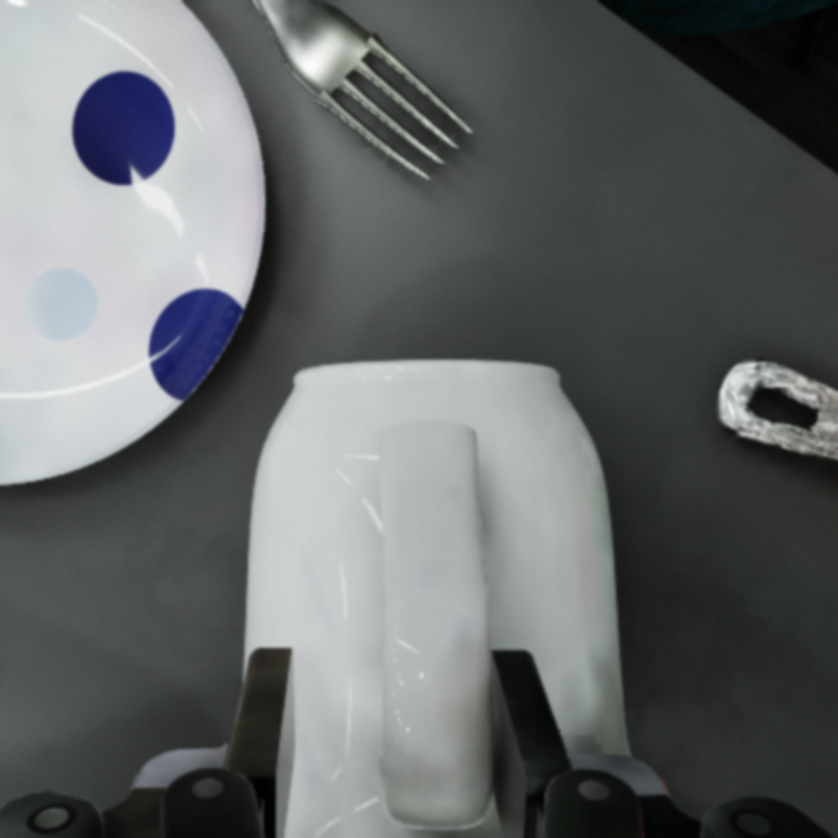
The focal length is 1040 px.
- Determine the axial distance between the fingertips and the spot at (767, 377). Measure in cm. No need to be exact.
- About 10 cm
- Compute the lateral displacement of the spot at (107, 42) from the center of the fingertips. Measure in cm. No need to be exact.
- 7 cm to the left
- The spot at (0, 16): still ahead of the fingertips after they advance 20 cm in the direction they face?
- No
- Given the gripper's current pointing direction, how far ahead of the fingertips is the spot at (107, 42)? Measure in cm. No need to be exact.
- About 12 cm
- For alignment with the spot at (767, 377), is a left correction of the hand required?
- No
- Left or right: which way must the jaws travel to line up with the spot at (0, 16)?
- Left
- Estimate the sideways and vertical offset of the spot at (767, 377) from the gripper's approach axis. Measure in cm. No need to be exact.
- 10 cm to the right; 3 cm up
